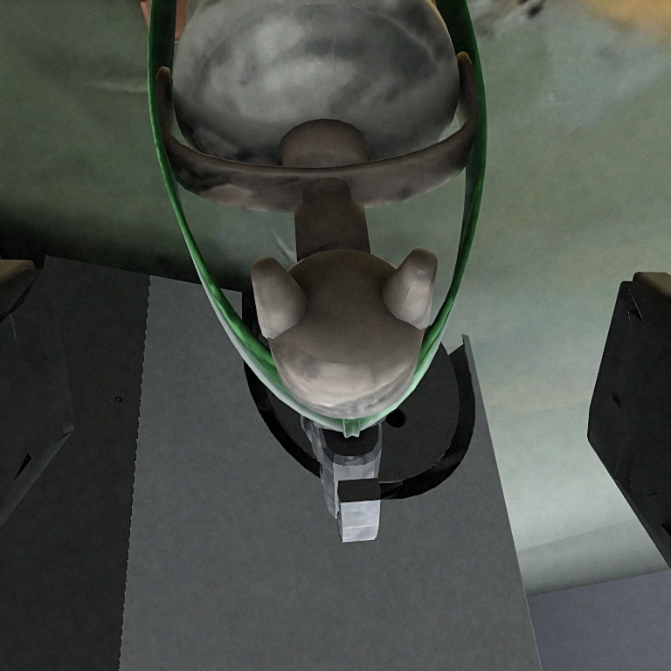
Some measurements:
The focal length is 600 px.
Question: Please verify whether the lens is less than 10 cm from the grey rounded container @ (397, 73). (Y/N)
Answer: N

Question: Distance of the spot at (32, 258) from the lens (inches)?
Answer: 18.4 in

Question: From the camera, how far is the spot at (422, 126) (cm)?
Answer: 20.6 cm

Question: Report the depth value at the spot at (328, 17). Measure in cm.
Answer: 17.3 cm

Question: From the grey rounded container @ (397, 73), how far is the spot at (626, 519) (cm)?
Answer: 185.8 cm

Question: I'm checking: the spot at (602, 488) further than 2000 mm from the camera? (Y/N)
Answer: N

